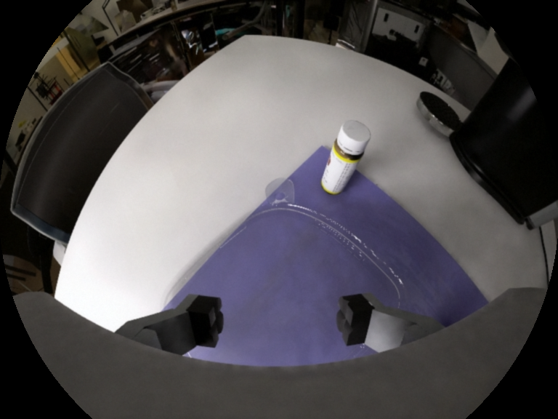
I need to know: is the white bottle near (x=332, y=184) nearer the camera than the spot at (x=421, y=164) is? (yes/no)
=> Yes.
Ranking the spot at (x=205, y=312) and the spot at (x=200, y=221) by distance from the camera, which comes out farther?
=> That would be the spot at (x=200, y=221).
How far is the spot at (x=150, y=274) from me, looking through this camera?
=> Maybe 159 mm.
What distance is the spot at (x=174, y=262) from the camera at?
=> Approximately 164 mm.
